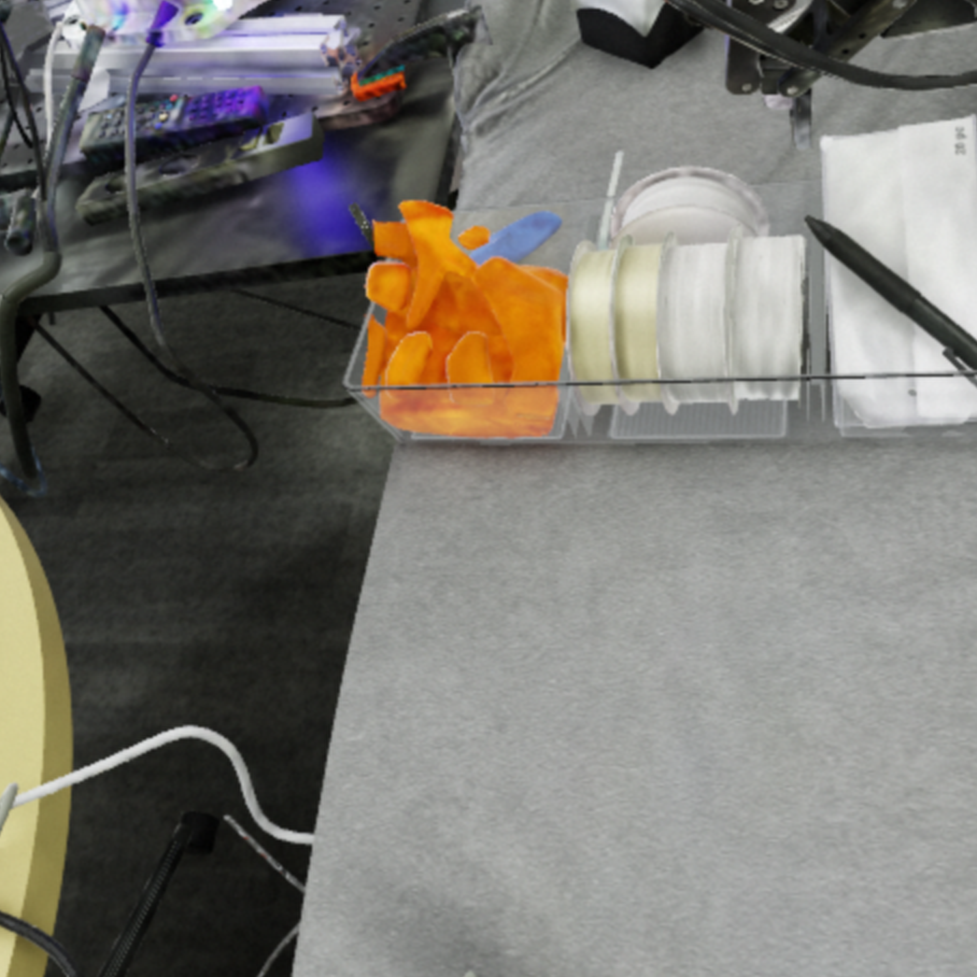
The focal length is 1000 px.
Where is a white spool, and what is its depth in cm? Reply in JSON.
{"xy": [762, 267], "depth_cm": 42.9}
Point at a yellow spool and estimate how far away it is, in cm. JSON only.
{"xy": [631, 345], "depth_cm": 44.6}
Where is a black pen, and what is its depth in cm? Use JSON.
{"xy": [896, 287], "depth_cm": 44.2}
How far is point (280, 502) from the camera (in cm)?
153.2
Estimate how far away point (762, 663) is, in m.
0.41
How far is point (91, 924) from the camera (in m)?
1.21
